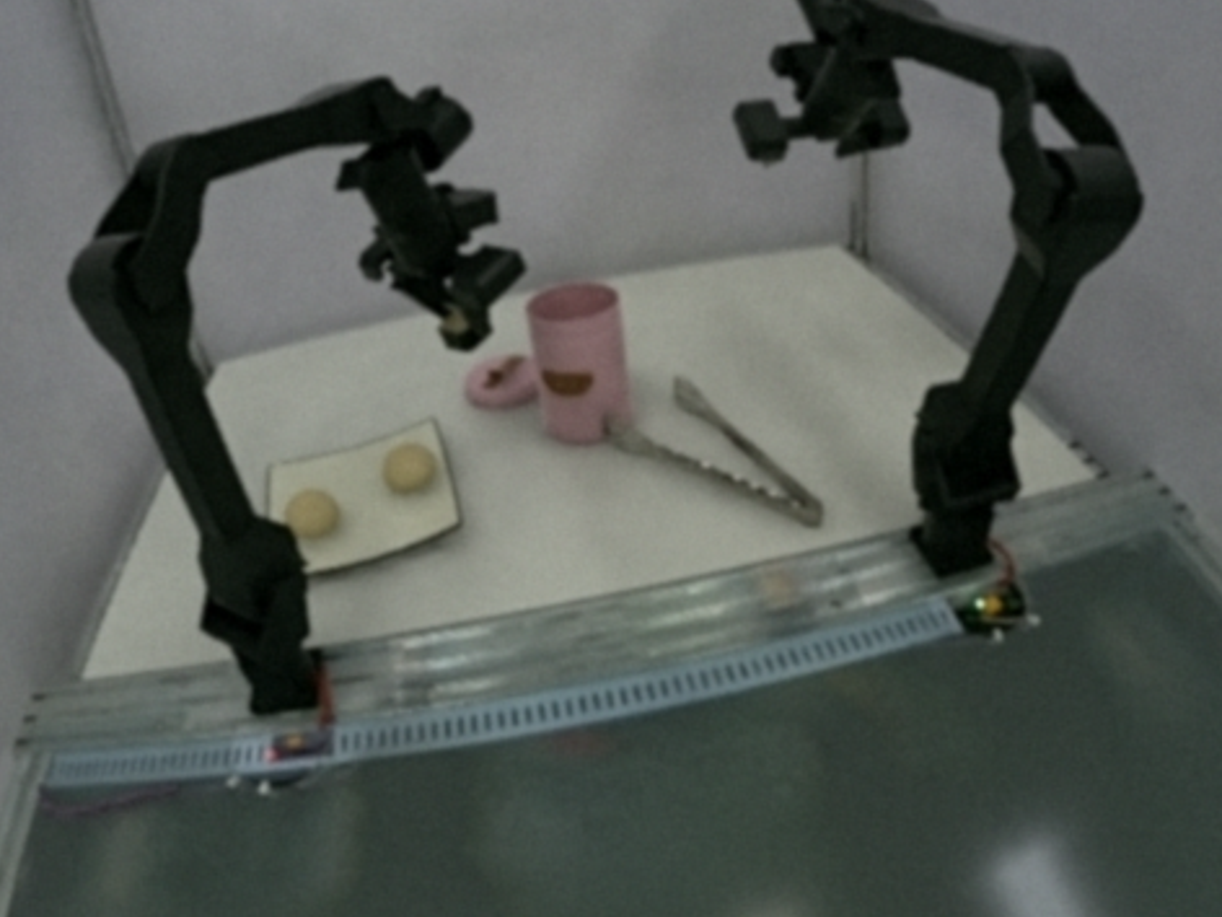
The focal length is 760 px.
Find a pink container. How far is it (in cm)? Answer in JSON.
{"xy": [588, 322], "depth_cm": 77.1}
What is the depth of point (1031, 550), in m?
0.615
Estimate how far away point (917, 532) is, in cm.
64.3
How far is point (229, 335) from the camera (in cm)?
125.7
